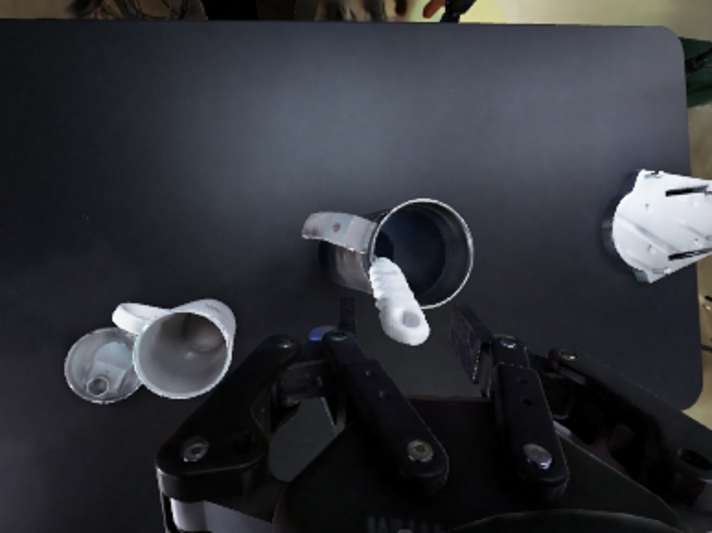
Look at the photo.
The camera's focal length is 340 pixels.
Query: How far back from the lens is the white mug at 188,346? Roughly is fine. Don't use digits.
Result: Forty-three centimetres
Query: Could you estimate how far the white brush at 387,282 is from the camera? Roughly is fine. Don't use digits.
Result: Nineteen centimetres
Query: Depth-wise, how much farther is pixel 466,48 than pixel 308,524? Roughly is fine. Don't use digits.
Result: Forty-five centimetres
Query: What depth does the camera see the flat white plate at 648,232 at? Roughly is fine. Don't use digits.
Result: Fifty-nine centimetres
Query: From the camera, how far is pixel 273,311? Roughly is fine. Don't use digits.
Result: Forty-six centimetres
Query: Give an estimate of the distance between the white brush at 387,282 and the flat white plate at 648,232. Roughly is fine. Don't use digits.
Result: Sixty-two centimetres
Query: Which is at a greater distance from the camera, pixel 501,328 or pixel 368,498?
Result: Pixel 501,328
Query: Work out how far pixel 654,447 is from the camera's viewpoint. Roughly is fine. Don't use digits.
Result: Nine centimetres
